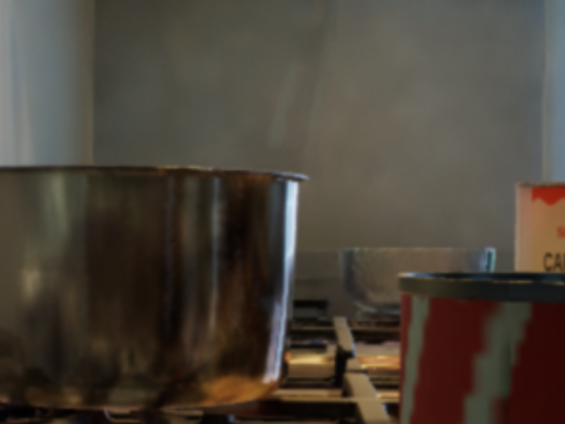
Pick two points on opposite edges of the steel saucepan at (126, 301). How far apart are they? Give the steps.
True size ≈ 10.3 cm
Endpoints: (126, 166), (126, 410)
Size in the image = 410 - 166 = 244 px
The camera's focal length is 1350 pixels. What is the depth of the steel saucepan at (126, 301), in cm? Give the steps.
Depth = focal length · true size / size in the image = 1350 · 10.3 / 244 = 57.0 cm
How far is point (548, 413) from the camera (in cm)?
23.1
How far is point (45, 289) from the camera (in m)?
0.567
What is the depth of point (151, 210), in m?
0.563
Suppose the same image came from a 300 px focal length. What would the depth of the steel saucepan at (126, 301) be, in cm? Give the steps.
Depth = focal length · true size / size in the image = 300 · 10.3 / 244 = 12.7 cm
